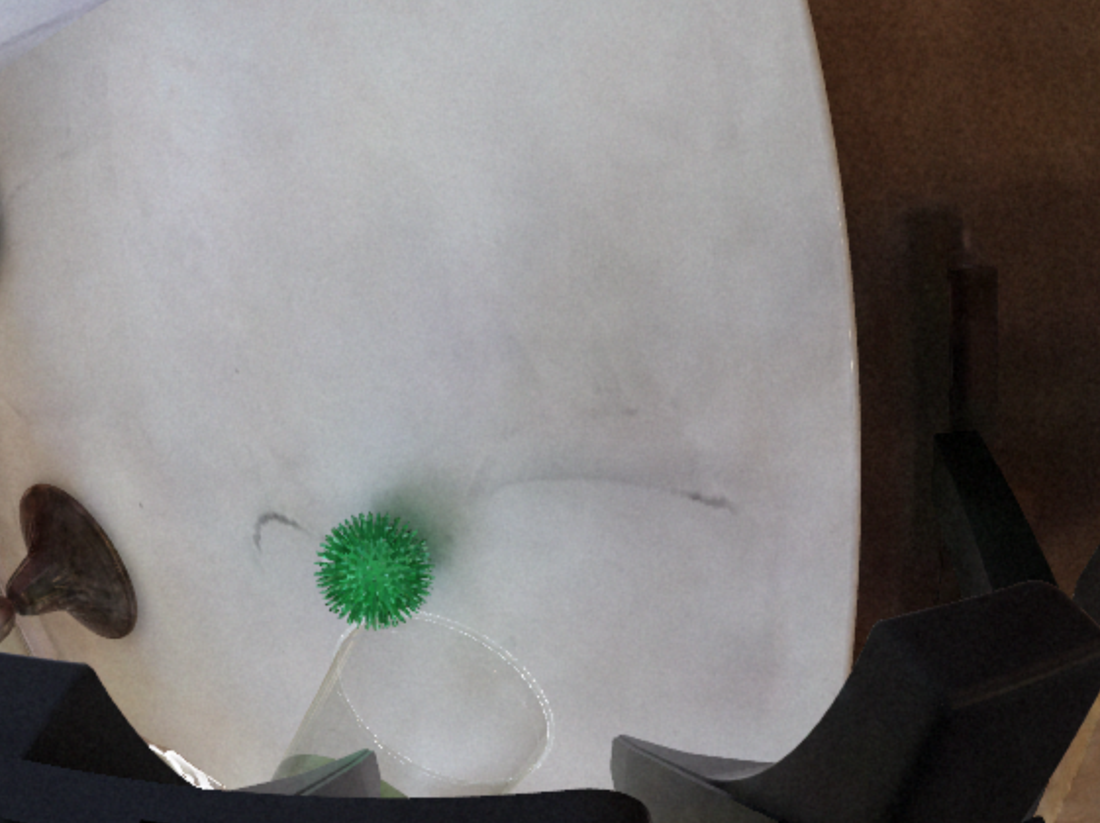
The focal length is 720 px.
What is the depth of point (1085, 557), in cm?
85.3
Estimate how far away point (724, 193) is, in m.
0.171
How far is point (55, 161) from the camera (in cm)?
26.1
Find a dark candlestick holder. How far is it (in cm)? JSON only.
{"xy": [99, 592], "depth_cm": 31.6}
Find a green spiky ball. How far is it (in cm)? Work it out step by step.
Pixel: (369, 559)
Opposite edges: (346, 519), (403, 622)
Size in the image = sqrt((403 - 346)^2 + (622 - 519)^2) = 118 px
Real size ≈ 3.8 cm
Distance = focal length * real size / size in the image = 720 * 3.8 / 118 = 23.2 cm
